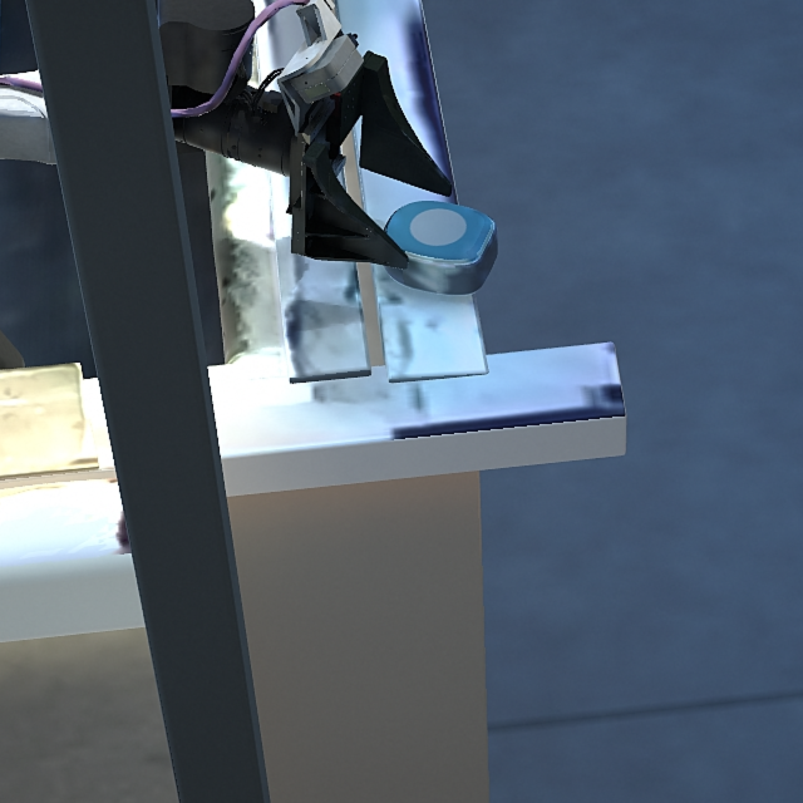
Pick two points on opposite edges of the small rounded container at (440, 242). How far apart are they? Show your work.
True size ≈ 7.4 cm
Edge pixels: (430, 293), (448, 203)
Size in pixels = √((448 - 430)² + (293 - 203)²) = 92 px
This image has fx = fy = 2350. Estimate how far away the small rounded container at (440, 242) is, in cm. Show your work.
Distance = focal length · true size / size in pixels = 2350 · 7.4 / 92 = 189.0 cm
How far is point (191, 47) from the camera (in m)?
1.731
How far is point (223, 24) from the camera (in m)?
1.719
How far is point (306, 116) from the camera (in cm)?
173.0
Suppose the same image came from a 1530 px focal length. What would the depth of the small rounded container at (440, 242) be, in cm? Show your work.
Distance = focal length · true size / size in pixels = 1530 · 7.4 / 92 = 123.1 cm
